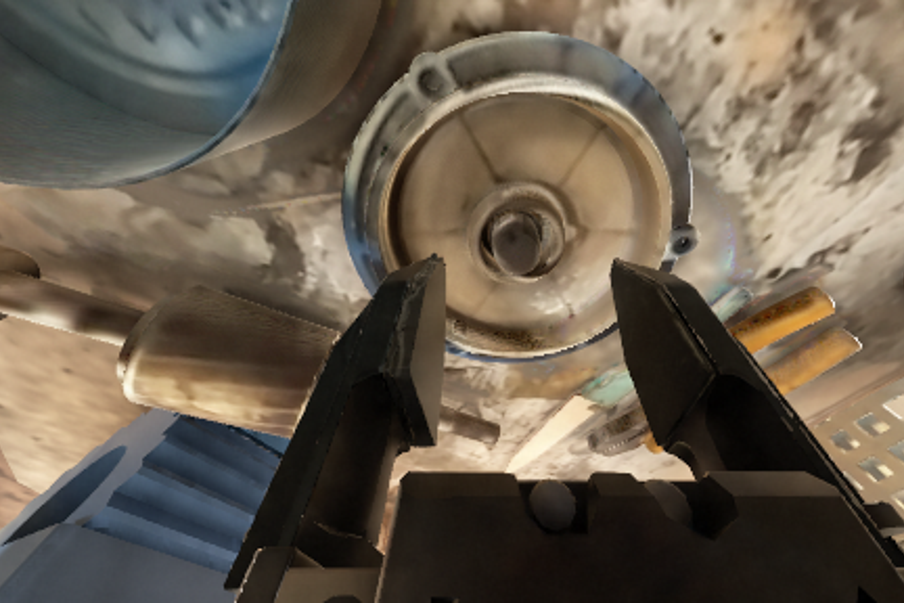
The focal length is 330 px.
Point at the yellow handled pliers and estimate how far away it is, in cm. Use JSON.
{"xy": [806, 310], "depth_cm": 13.7}
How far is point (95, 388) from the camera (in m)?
0.174
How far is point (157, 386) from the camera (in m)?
0.110
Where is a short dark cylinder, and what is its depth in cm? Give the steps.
Pixel: (513, 229)
Endpoints: (508, 213), (523, 274)
Size in the image = √((523 - 508)² + (274 - 213)²) = 63 px
Physical size ≈ 2.1 cm
Depth = focal length × physical size / size in the image = 330 × 2.1 / 63 = 11.0 cm
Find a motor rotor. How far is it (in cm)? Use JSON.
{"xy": [224, 356], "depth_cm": 11.4}
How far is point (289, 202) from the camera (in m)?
0.119
